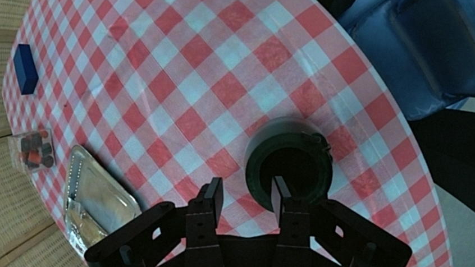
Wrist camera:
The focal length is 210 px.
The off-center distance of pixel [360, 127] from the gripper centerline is 5 in to the right.
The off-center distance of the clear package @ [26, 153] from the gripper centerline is 16 in to the left.
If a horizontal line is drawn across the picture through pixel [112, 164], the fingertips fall below it.
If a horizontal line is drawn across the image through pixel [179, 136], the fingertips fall below it.
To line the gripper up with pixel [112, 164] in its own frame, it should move 8 in to the left and 1 in down.
